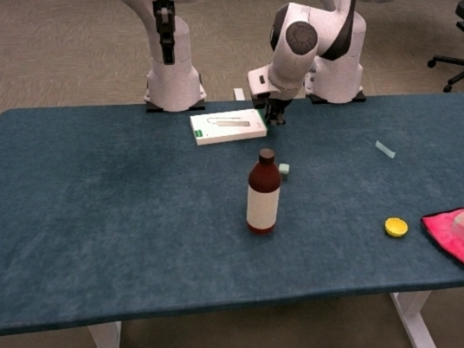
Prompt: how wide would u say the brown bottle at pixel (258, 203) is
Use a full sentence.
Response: Side to side, the width of the brown bottle at pixel (258, 203) is about 6.2cm.

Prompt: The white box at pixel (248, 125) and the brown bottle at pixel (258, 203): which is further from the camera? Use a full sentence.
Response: Ranking the white box at pixel (248, 125) and the brown bottle at pixel (258, 203) by depth, the farther comes out as the white box.

